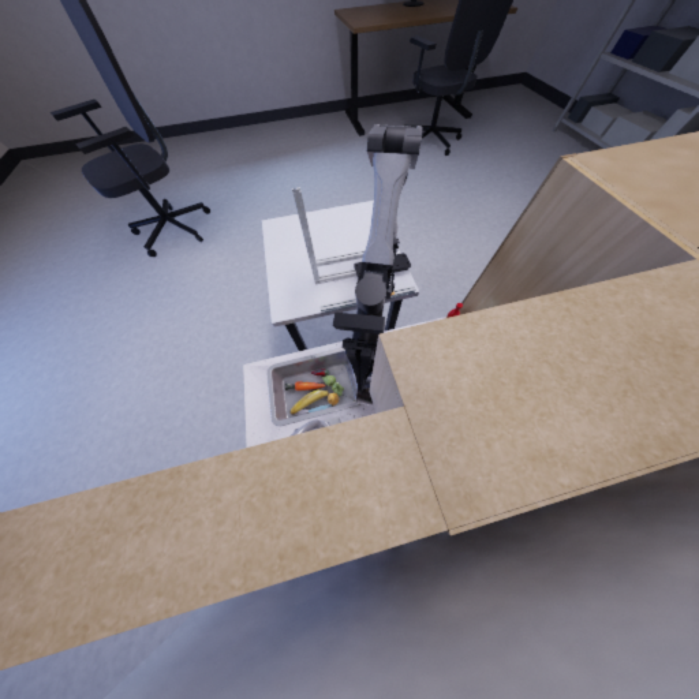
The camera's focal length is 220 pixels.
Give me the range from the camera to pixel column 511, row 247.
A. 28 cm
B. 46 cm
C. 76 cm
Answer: B.
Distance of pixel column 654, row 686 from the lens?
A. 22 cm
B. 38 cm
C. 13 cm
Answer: C.
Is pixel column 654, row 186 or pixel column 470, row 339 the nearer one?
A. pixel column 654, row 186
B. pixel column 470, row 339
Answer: B.
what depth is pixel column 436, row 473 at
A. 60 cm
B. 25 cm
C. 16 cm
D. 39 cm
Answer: C.
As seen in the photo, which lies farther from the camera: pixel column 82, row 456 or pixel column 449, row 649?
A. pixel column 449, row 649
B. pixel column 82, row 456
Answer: B.
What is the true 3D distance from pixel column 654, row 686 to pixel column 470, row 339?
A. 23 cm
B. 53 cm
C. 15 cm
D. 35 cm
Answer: A.
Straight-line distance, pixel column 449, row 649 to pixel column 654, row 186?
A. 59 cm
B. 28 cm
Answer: A.
